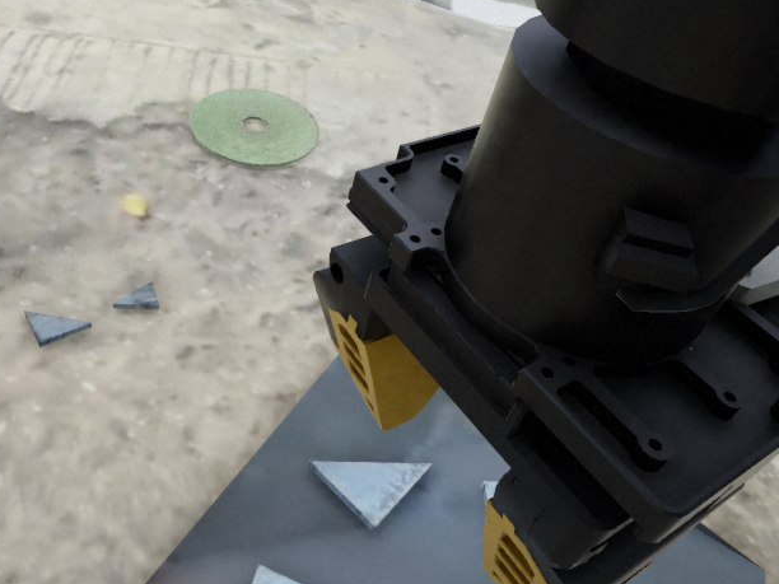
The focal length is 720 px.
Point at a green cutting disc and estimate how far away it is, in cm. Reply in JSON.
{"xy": [289, 130], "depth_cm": 44.1}
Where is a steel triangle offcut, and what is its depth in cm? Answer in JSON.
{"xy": [388, 482], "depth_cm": 25.6}
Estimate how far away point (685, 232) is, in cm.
11.2
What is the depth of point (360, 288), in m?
0.18
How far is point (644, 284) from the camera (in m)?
0.12
